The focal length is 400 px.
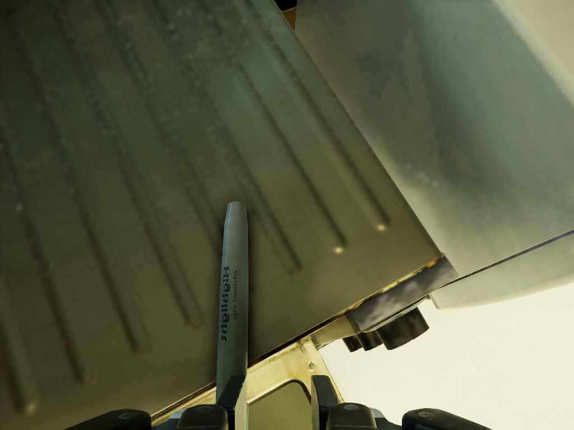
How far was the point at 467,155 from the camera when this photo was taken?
0.294 m

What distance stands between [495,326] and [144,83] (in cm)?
44.0

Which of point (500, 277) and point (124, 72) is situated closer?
point (124, 72)

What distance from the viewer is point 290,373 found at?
368mm

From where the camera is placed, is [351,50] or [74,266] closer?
[74,266]

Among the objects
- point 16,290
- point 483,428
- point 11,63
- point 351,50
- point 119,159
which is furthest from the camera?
point 351,50

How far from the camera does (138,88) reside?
0.250 meters

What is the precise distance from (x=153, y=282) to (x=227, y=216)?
5.2 centimetres

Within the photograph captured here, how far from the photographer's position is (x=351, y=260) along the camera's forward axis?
220 millimetres

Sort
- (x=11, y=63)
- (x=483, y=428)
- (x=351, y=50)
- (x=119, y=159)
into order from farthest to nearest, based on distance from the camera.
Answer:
(x=351, y=50), (x=11, y=63), (x=119, y=159), (x=483, y=428)

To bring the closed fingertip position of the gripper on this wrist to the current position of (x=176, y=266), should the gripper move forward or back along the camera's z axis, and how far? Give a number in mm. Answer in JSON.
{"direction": "forward", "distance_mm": 64}

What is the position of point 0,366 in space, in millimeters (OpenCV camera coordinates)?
(-139, 73, 194)

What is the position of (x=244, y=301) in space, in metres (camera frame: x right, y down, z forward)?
(-0.021, 0.043, 0.197)

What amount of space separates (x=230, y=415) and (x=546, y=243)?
0.758ft

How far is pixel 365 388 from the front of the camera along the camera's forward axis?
0.431m

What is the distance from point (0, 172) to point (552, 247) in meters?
0.332

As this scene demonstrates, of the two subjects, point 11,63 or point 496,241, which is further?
point 496,241

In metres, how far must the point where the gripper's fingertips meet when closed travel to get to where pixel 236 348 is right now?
0.044

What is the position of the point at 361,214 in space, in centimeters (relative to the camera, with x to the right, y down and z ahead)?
(4.3, 0.0, 22.9)

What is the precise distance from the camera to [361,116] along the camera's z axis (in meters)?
0.435

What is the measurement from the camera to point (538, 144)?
0.231 metres

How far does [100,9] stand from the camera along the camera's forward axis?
27.0 cm

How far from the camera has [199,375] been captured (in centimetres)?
19.7

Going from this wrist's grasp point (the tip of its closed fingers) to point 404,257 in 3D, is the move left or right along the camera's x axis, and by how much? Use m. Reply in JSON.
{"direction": "right", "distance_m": 0.067}

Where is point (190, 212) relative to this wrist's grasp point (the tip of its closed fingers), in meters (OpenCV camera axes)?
(-0.052, -0.072, 0.075)

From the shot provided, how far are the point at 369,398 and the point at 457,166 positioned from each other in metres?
0.265

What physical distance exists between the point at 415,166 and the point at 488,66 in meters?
0.132
